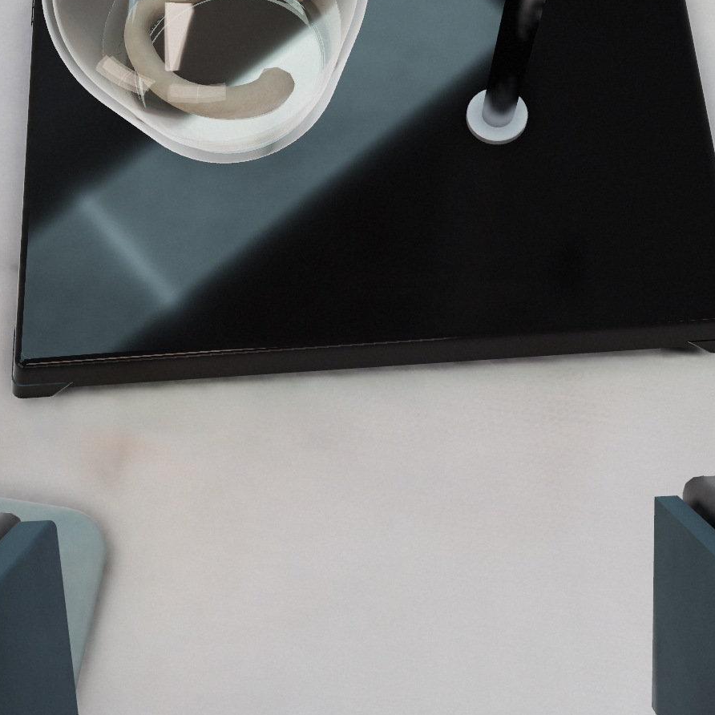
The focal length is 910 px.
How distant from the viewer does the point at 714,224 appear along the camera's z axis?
0.770ft

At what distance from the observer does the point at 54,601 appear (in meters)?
0.077

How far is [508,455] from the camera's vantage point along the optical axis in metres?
0.232

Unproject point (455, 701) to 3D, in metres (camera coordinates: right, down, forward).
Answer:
(0.023, 0.082, 0.216)

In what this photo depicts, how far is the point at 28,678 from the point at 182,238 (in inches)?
7.10

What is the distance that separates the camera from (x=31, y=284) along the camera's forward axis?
23.8 cm

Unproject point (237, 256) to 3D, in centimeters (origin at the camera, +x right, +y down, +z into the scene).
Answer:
(-3.1, -2.6, 23.8)

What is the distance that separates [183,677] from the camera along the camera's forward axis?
0.220 metres

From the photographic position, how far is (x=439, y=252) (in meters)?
0.236

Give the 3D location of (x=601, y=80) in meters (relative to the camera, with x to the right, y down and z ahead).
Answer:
(0.067, -0.076, 0.248)

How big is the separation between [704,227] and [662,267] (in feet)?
0.052

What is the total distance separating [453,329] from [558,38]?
9.1 centimetres

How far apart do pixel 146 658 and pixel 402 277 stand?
11.4 cm

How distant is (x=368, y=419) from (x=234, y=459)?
3.6 cm

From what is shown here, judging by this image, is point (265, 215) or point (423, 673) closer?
point (423, 673)

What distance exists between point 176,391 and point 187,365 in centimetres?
1.1

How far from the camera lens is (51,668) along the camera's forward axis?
75 mm

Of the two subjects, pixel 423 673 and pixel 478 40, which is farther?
pixel 478 40

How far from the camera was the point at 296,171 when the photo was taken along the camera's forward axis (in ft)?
0.801

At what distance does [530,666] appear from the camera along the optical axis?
8.55 inches
